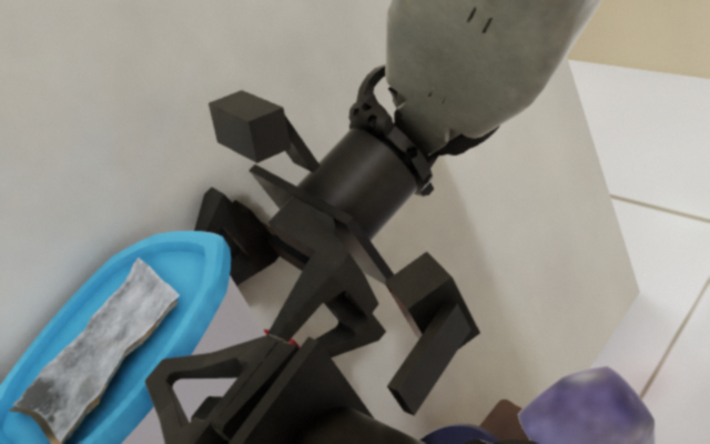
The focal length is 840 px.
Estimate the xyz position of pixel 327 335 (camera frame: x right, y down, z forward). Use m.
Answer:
(-0.016, 0.065, 0.480)

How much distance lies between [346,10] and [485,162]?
21.8cm

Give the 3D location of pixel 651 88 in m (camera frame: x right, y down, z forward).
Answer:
(0.445, -0.201, 1.260)

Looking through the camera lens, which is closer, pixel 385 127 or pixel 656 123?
pixel 385 127

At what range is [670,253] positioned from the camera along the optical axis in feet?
3.416

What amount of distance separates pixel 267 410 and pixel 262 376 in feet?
0.091

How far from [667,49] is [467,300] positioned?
667 millimetres

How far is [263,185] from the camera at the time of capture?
0.536 meters

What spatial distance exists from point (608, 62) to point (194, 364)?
43.67 inches

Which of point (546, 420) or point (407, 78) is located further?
point (546, 420)

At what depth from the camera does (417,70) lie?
0.461 metres

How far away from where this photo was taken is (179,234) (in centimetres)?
47.9

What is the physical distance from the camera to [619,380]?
63.0 cm

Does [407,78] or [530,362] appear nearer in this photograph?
[407,78]

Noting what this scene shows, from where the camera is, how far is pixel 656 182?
3.706 ft

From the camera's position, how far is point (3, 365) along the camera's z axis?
473mm

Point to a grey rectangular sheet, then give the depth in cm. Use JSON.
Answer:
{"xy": [138, 312], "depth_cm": 44.6}

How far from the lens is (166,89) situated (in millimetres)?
503
